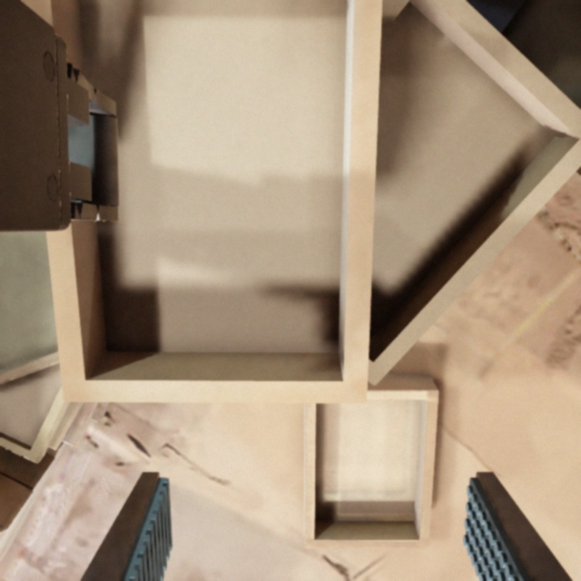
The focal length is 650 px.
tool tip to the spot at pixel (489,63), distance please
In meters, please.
0.240
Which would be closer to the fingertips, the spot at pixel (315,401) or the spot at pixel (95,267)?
spot at pixel (315,401)
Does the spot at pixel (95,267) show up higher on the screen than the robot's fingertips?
yes
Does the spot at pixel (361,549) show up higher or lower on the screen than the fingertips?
lower
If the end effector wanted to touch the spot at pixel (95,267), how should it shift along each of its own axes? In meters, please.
left by 0.094, up by 0.044, forward by 0.108
